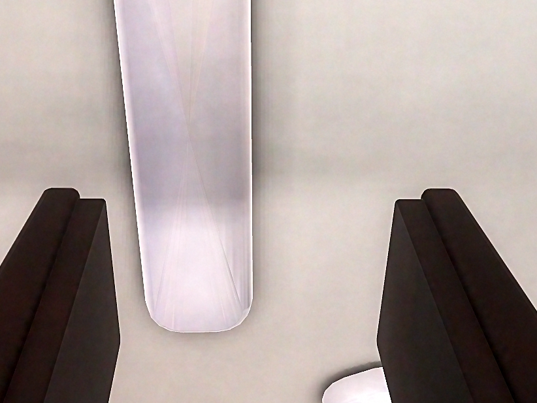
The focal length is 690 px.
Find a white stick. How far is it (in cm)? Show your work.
Pixel: (183, 208)
Endpoints: (127, 127), (251, 125)
Size in pixels = sqrt((251 - 127)^2 + (127 - 125)^2) = 124 px
True size: about 2.0 cm
Depth = focal length * true size / size in pixels = 690 * 2.0 / 124 = 11.1 cm
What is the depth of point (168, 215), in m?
0.120
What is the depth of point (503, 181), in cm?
12.6
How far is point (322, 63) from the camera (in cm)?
11.4
